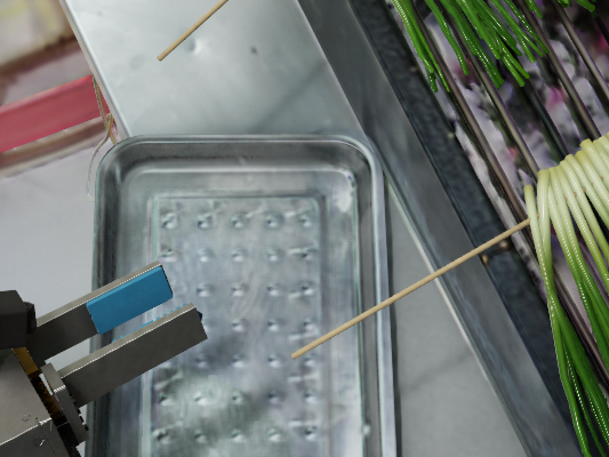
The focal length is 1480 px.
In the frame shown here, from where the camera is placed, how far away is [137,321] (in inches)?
40.32

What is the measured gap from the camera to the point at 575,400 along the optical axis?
78.6 cm

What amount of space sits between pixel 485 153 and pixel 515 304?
0.096 metres

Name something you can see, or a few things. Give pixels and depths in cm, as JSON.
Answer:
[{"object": "green onion skewer", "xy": [480, 19], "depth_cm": 88.5}]

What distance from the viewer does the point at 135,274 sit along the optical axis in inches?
32.60

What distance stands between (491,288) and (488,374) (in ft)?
0.308

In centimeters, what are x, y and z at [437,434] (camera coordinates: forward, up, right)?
(99.9, -13.9, 8.9)

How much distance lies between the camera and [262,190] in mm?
1068

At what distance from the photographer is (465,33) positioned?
2.880 feet

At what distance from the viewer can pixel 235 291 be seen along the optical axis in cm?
103.4

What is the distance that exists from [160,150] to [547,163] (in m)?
0.289

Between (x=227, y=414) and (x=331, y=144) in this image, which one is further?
(x=331, y=144)

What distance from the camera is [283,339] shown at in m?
1.021

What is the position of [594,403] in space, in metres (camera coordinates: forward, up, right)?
(0.781, -0.093, 0.153)

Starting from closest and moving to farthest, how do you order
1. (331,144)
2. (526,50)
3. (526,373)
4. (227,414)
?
(526,50), (526,373), (227,414), (331,144)

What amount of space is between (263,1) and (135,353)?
16.93 inches

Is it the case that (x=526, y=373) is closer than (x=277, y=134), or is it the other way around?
(x=526, y=373)

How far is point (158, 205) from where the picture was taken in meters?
1.060
